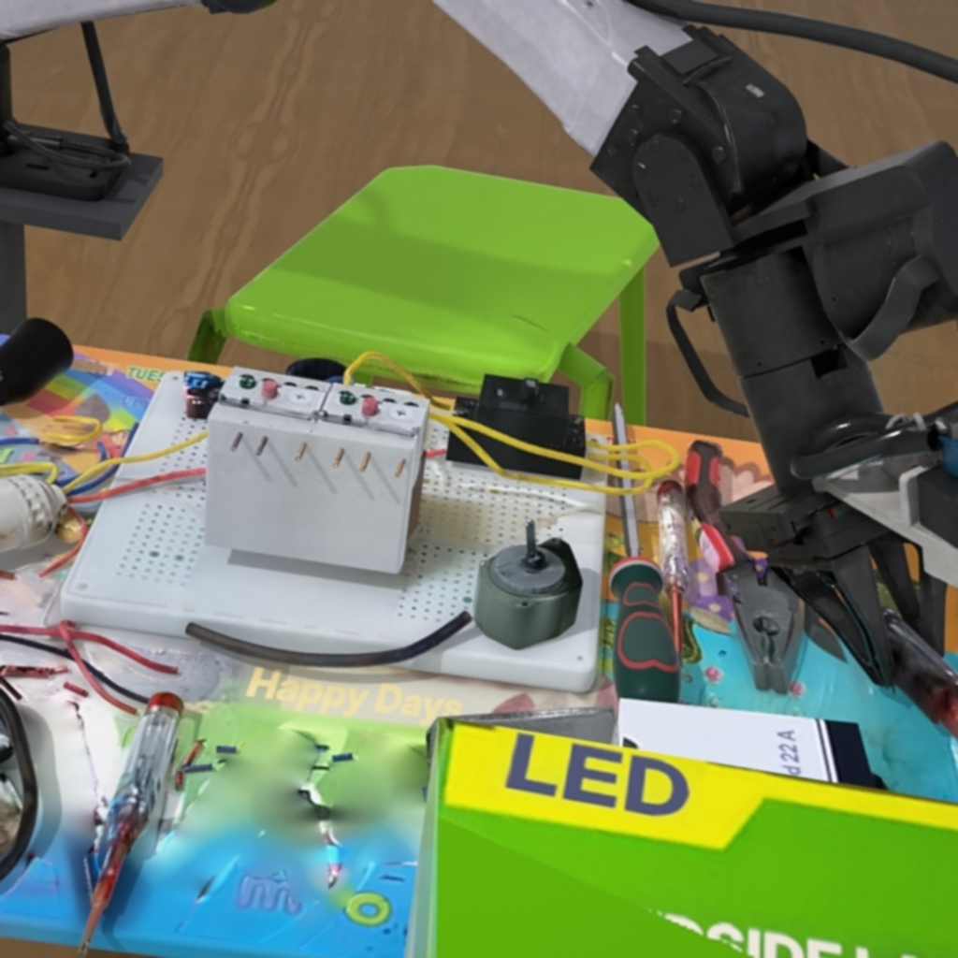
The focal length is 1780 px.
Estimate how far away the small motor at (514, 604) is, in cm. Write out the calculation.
Actual size ≈ 5.8 cm
Endpoints: (483, 634), (572, 551)
Size in pixels = √((572 − 483)² + (634 − 551)²) = 122 px
Distance from the camera = focal length × actual size ÷ size in pixels = 1780 × 5.8 ÷ 122 = 84.6 cm
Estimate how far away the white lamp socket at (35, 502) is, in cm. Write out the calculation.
Actual size ≈ 3.1 cm
Endpoints: (33, 479), (40, 543)
Size in pixels = √((40 − 33)² + (543 − 479)²) = 64 px
Distance from the camera = focal length × actual size ÷ size in pixels = 1780 × 3.1 ÷ 64 = 86.2 cm
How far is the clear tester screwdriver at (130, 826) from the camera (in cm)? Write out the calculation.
Actual size ≈ 1.6 cm
Endpoints: (105, 818), (145, 831)
Size in pixels = √((145 − 105)² + (831 − 818)²) = 42 px
Distance from the camera = focal length × actual size ÷ size in pixels = 1780 × 1.6 ÷ 42 = 67.8 cm
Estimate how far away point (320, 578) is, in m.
0.828
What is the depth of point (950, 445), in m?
0.709
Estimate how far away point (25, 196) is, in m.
1.090
